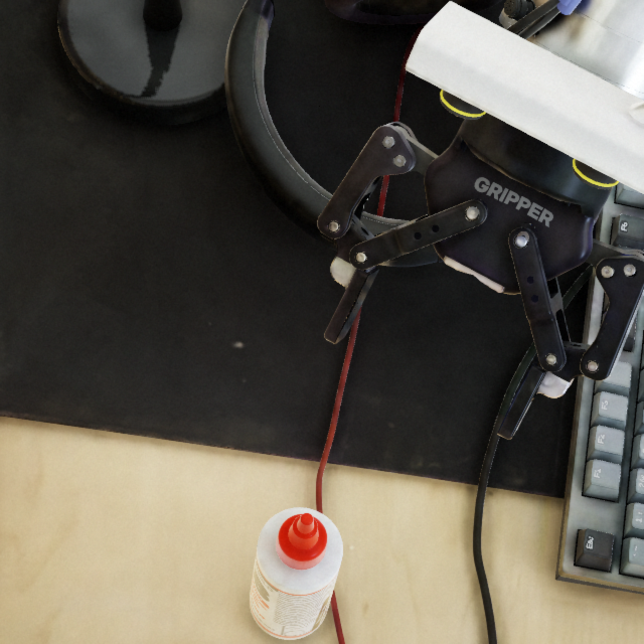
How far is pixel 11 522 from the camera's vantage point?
1.135 metres

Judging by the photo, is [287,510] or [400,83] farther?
[400,83]

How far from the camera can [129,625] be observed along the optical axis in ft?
3.670

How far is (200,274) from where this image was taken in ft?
3.911

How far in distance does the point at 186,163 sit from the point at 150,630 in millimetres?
268

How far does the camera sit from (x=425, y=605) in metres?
1.134

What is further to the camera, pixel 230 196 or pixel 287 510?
pixel 230 196

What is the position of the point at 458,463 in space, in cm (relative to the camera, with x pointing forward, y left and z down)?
(116.1, -7.3, 7.6)

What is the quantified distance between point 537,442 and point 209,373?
18.1 centimetres

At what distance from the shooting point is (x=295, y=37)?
1.253m

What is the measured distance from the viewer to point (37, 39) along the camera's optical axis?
123.7 centimetres

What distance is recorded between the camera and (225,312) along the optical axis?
3.886 feet

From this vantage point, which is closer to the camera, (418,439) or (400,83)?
(418,439)

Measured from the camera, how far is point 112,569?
112.9 cm

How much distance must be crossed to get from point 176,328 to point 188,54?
0.522 feet

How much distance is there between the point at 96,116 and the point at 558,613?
379mm

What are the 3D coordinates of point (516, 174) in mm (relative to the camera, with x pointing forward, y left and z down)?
(954, -86, -65)

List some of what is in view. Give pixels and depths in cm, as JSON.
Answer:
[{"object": "red cable", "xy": [336, 414], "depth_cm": 116.2}, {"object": "black headphones", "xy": [301, 204], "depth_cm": 115.5}, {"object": "white glue bottle", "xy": [292, 596], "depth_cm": 103.9}, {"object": "black cable", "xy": [478, 557], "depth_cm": 113.9}]
